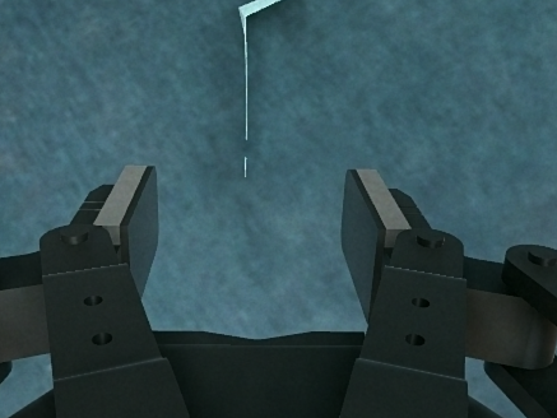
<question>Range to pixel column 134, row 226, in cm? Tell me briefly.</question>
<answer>Maybe 12.5 centimeters.</answer>
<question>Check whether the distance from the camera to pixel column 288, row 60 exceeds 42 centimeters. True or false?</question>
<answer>false</answer>
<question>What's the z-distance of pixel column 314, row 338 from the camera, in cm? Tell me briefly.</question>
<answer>About 9.0 centimeters.</answer>
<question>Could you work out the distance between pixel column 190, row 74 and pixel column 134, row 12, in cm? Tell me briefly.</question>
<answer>About 3.0 centimeters, straight-line.</answer>
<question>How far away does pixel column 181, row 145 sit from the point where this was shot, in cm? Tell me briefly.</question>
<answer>About 23.4 centimeters from the camera.</answer>
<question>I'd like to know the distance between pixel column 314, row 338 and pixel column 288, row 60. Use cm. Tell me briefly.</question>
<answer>It comes to 16.0 centimeters.</answer>
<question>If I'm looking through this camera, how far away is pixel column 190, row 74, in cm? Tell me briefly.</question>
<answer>It's about 23.0 centimeters away.</answer>
